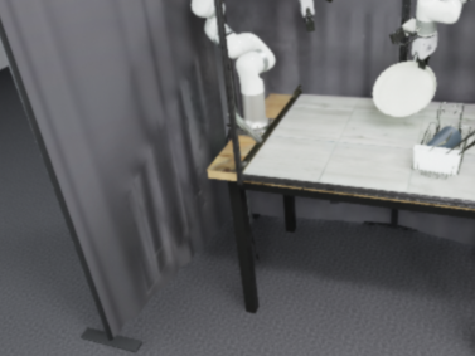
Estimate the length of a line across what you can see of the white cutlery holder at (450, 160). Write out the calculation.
Real size ≈ 15.4 cm
Edge pixels: (413, 156), (459, 163)
Size in pixels = √((459 − 413)² + (163 − 156)²) = 47 px
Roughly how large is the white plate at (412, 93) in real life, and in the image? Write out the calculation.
Real size ≈ 24.9 cm
Edge pixels: (372, 89), (435, 89)
Size in pixels = 435 − 372 = 63 px
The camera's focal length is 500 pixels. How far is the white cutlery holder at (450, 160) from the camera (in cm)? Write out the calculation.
Depth = focal length × real size ÷ size in pixels = 500 × 15.4 ÷ 47 = 163.8 cm
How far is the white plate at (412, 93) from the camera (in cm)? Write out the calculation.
Depth = focal length × real size ÷ size in pixels = 500 × 24.9 ÷ 63 = 197.6 cm
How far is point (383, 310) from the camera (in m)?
2.314
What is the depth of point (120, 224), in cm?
218.9
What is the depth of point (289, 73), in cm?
249.4
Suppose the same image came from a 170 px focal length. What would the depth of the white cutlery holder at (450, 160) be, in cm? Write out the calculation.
Depth = focal length × real size ÷ size in pixels = 170 × 15.4 ÷ 47 = 55.7 cm
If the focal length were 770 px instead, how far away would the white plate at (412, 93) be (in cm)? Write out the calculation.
Depth = focal length × real size ÷ size in pixels = 770 × 24.9 ÷ 63 = 304.3 cm
